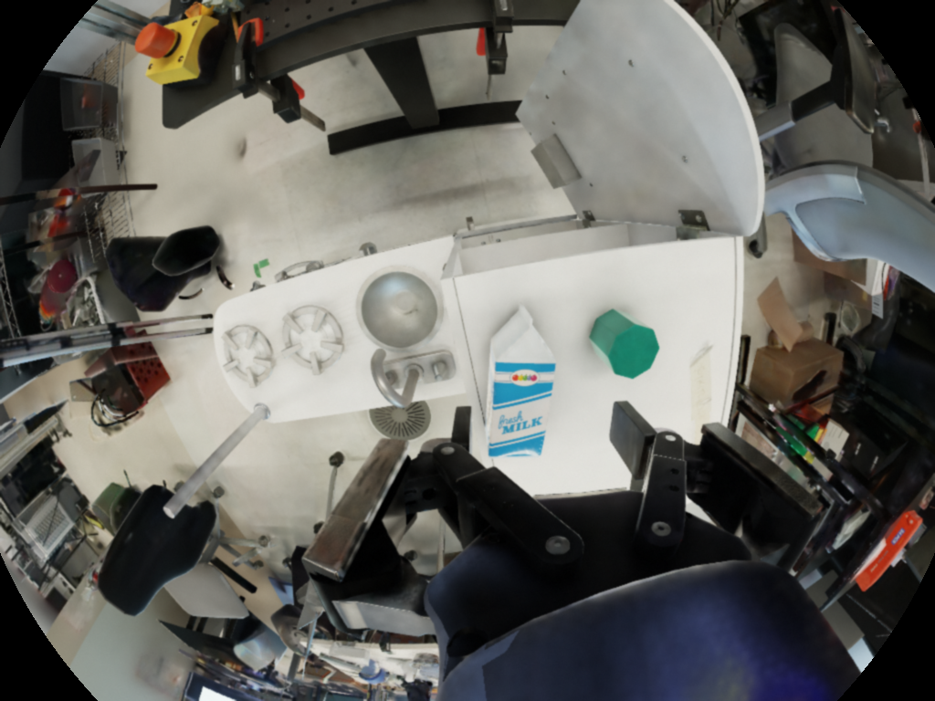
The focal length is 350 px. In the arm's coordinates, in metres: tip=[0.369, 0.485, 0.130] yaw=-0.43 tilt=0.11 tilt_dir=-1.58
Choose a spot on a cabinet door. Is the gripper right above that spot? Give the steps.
Cabinet door: at (634, 87)
Where the gripper would land: (524, 369)
Gap right in the picture ≈ 0.124 m
Gap up in the picture ≈ 0.226 m
Picture right, in the arm's axes = (cos(yaw), sin(yaw)) = (cos(-0.43), sin(-0.43)) = (0.909, -0.417)
Picture up, in the arm's axes = (-sin(yaw), cos(yaw)) = (0.417, 0.909)
Move = gap right × picture right + gap up × picture up = 0.124 × (0.909, -0.417) + 0.226 × (0.417, 0.909) = (0.207, 0.154) m
Goal = tip + move = (0.369, 0.485) + (0.207, 0.154) = (0.576, 0.639) m
Distance to move = √(0.207² + 0.154²) = 0.258 m
Lined up (within 0.02 m)? 0.258 ≥ 0.02, so no
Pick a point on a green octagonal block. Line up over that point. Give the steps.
Green octagonal block: at (629, 360)
Where the gripper would land: (524, 369)
Gap right in the picture ≈ 0.073 m
Gap up in the picture ≈ 0.002 m
Picture right, in the arm's axes = (cos(yaw), sin(yaw)) = (cos(-0.43), sin(-0.43)) = (0.909, -0.417)
Picture up, in the arm's axes = (-sin(yaw), cos(yaw)) = (0.417, 0.909)
Move = gap right × picture right + gap up × picture up = 0.073 × (0.909, -0.417) + 0.002 × (0.417, 0.909) = (0.067, -0.029) m
Goal = tip + move = (0.369, 0.485) + (0.067, -0.029) = (0.436, 0.456) m
Distance to move = √(0.067² + (-0.029)²) = 0.073 m
Lined up before the move (within 0.02 m)? 0.073 ≥ 0.02, so no
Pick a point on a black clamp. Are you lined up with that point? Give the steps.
Black clamp: at (496, 57)
Where the gripper would land: (524, 369)
Gap right in the picture ≈ 0.006 m (measured in the arm's xy plane; from this camera angle, the point appears left of the landing spot)
Gap up in the picture ≈ 0.282 m
Picture right, in the arm's axes = (cos(yaw), sin(yaw)) = (cos(-0.43), sin(-0.43)) = (0.909, -0.417)
Picture up, in the arm's axes = (-sin(yaw), cos(yaw)) = (0.417, 0.909)
Move = gap right × picture right + gap up × picture up = 0.006 × (0.909, -0.417) + 0.282 × (0.417, 0.909) = (0.123, 0.254) m
Goal = tip + move = (0.369, 0.485) + (0.123, 0.254) = (0.492, 0.739) m
Distance to move = √(0.123² + 0.254²) = 0.282 m
Lined up (within 0.02 m)? 0.282 ≥ 0.02, so no
